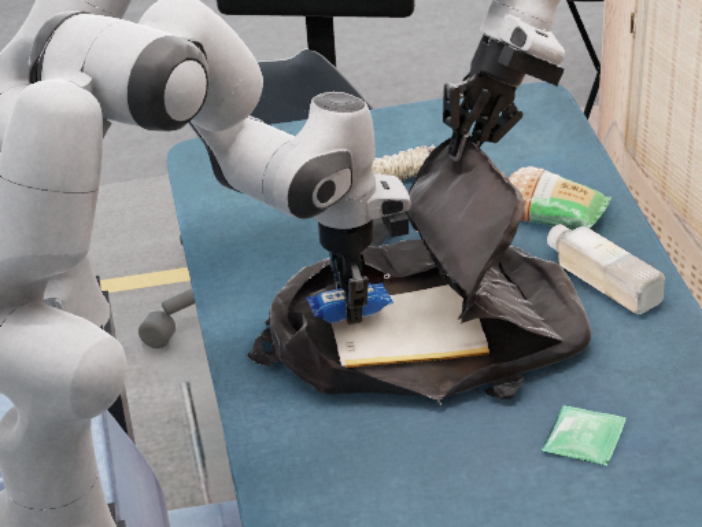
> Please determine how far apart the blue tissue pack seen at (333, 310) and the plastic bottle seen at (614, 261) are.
Roughly 0.41m
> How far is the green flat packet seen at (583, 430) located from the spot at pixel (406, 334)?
Roughly 0.31m
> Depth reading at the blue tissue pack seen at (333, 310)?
Roughly 2.38m
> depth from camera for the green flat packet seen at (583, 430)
Roughly 2.22m
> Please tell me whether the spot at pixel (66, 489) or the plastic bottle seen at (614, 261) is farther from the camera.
The plastic bottle seen at (614, 261)
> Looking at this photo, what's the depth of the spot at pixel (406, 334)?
Roughly 2.40m
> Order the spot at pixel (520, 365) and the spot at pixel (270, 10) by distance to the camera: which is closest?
The spot at pixel (520, 365)
